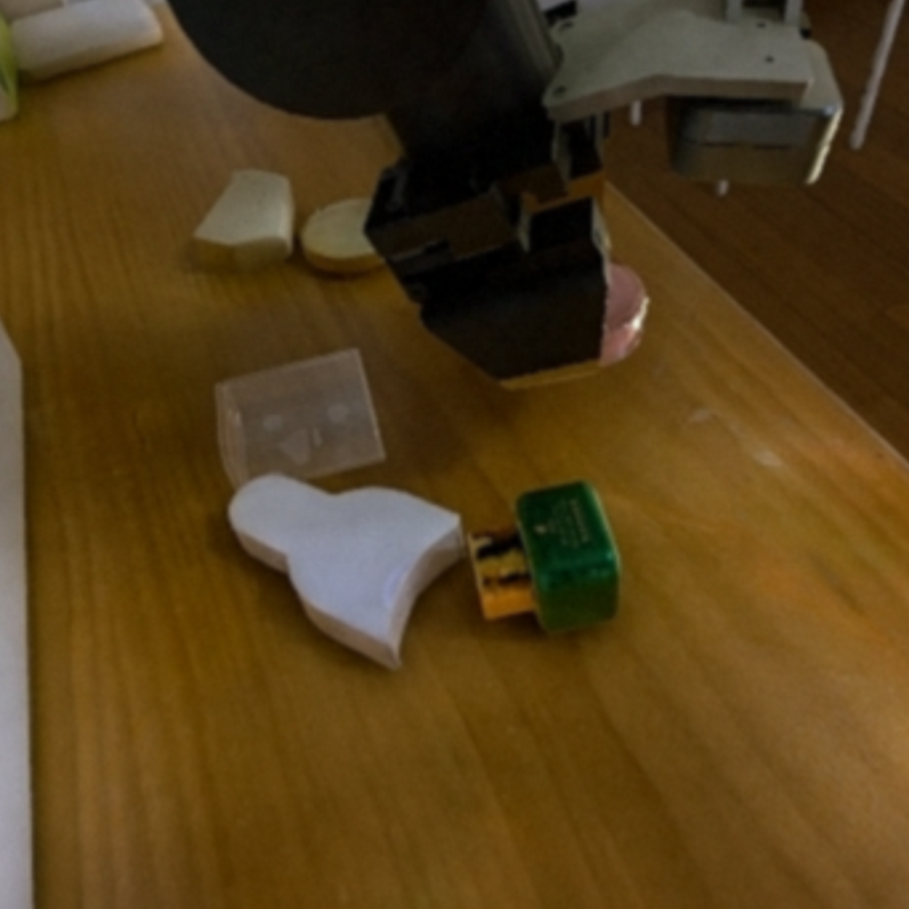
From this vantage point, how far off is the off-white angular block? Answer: 43.4 cm, roughly.
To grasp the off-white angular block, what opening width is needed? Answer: Close to 4.7 cm.
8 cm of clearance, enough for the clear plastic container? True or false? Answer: true
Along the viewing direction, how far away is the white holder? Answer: Close to 28.6 cm.
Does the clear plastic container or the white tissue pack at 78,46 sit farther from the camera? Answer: The white tissue pack sits farther back.
